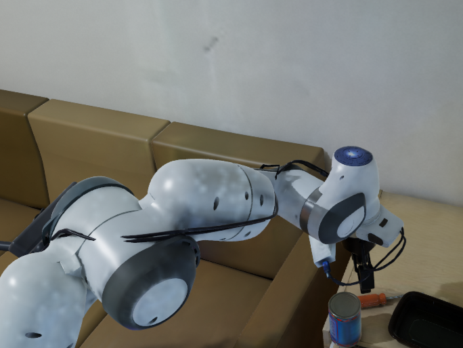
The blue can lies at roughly 117 cm from the camera.
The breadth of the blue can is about 7 cm.
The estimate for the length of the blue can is 13 cm.
